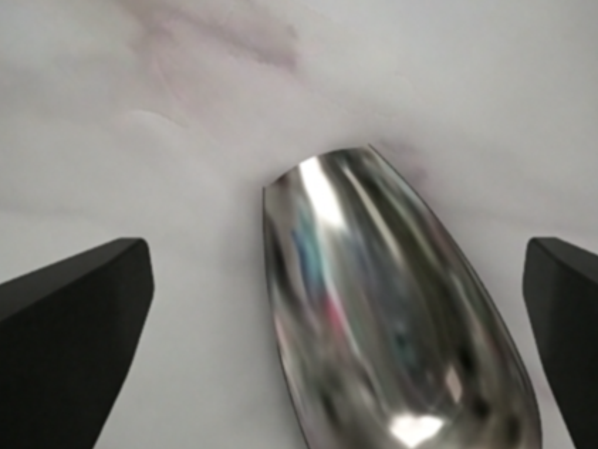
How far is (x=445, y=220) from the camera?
0.30 metres

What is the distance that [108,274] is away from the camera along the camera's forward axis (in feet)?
0.27

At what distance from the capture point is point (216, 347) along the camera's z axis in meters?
0.29

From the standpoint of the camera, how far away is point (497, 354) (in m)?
0.26

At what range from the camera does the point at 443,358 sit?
0.934ft

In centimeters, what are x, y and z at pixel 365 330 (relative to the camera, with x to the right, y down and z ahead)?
(3.4, 5.2, 28.9)

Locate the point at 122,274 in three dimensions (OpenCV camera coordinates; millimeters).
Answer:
(-25, 7, 86)

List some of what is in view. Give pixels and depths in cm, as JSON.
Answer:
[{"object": "stainless steel scoop", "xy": [391, 361], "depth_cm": 29.0}]

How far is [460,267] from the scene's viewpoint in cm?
26.2

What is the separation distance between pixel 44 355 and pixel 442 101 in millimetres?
267

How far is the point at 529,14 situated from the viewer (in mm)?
307

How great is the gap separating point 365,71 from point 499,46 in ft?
0.25

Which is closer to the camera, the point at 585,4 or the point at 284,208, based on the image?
the point at 284,208

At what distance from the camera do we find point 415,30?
304 mm

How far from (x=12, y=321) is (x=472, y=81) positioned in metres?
0.28

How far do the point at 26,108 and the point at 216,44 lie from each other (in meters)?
0.10
